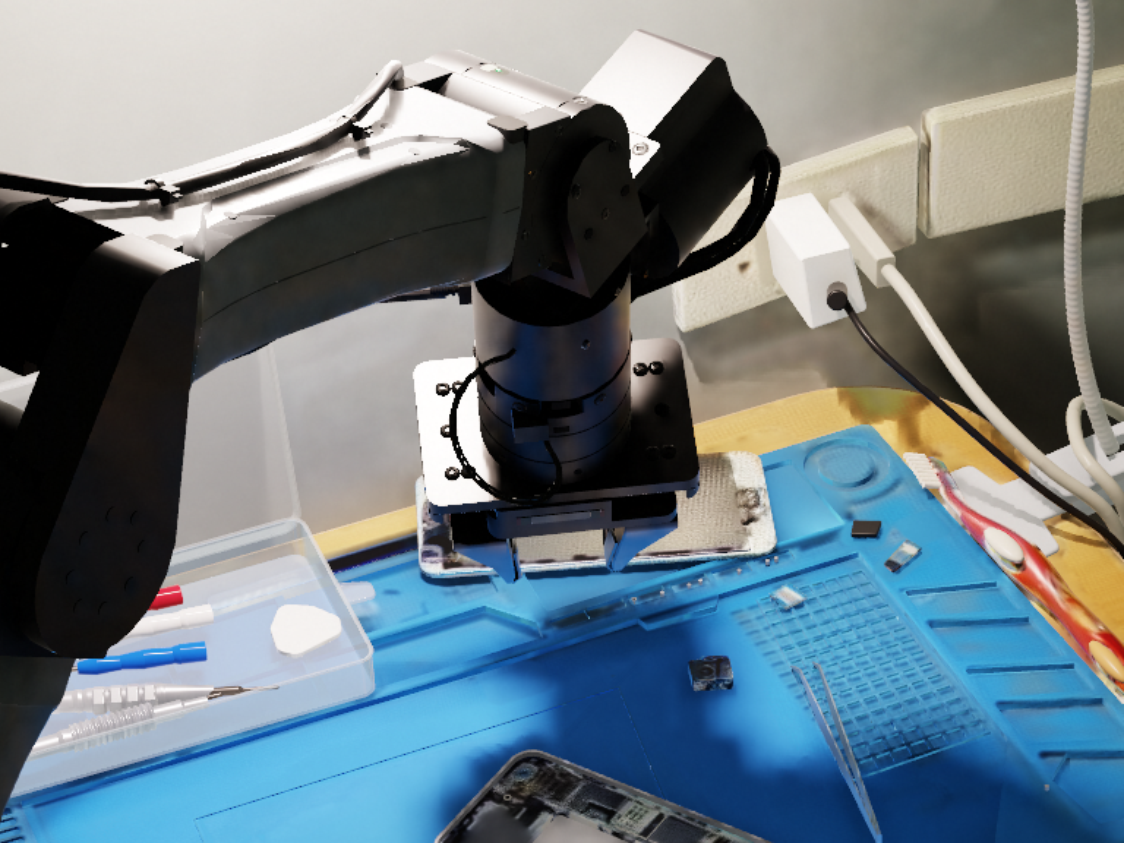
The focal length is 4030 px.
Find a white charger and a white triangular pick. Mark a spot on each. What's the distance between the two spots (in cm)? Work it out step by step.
White charger: pixel (798, 248), depth: about 171.8 cm
White triangular pick: pixel (313, 624), depth: about 169.3 cm
Gap across the image: about 26.0 cm
Depth gap = 171.8 - 169.3 = 2.5 cm
Straight-line distance = sqrt(gap across the image^2 + depth gap^2) = sqrt(26.0^2 + 2.5^2) = 26.1 cm
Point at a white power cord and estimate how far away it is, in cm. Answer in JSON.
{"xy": [969, 384], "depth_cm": 170.2}
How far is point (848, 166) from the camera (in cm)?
174.7
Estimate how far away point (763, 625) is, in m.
1.69
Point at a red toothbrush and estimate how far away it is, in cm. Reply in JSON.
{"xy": [1010, 549], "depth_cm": 167.9}
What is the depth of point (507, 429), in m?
1.48
